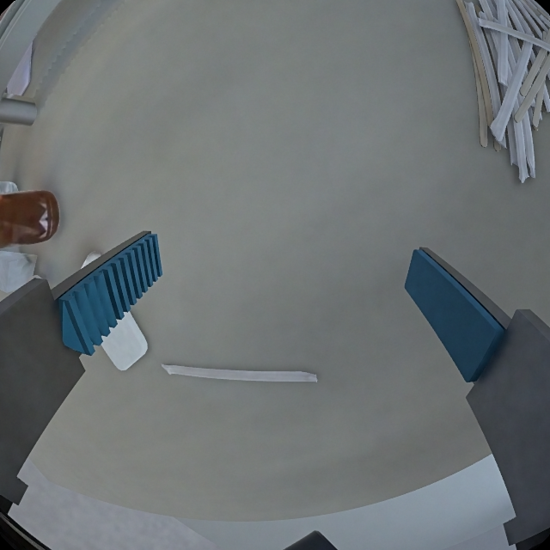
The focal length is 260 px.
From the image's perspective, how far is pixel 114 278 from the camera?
0.064 metres

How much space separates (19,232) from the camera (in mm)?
175

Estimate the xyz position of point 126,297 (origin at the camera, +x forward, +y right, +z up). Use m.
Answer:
(0.068, -0.044, -0.007)

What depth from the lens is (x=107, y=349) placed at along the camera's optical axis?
24.0cm

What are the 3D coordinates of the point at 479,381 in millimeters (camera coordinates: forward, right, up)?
(45, 48, -25)

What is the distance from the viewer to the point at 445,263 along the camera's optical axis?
7.1 cm

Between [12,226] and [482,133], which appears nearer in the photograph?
[482,133]

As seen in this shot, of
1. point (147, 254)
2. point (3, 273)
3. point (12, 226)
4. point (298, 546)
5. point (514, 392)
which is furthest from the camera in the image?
point (3, 273)

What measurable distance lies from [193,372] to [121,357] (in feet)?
0.292

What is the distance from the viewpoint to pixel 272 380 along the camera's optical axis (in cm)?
20.7

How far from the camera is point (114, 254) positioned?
0.217ft

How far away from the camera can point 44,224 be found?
204 millimetres

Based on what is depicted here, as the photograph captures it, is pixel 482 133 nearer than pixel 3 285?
Yes

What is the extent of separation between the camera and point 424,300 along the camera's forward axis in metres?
0.074

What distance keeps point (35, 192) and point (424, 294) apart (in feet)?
1.154

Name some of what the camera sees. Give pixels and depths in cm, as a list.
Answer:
- stray white stick (306, 377): 19.9 cm
- wrapped stick (509, 103): 10.6 cm

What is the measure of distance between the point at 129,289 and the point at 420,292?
9.2cm

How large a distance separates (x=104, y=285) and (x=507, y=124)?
0.836ft
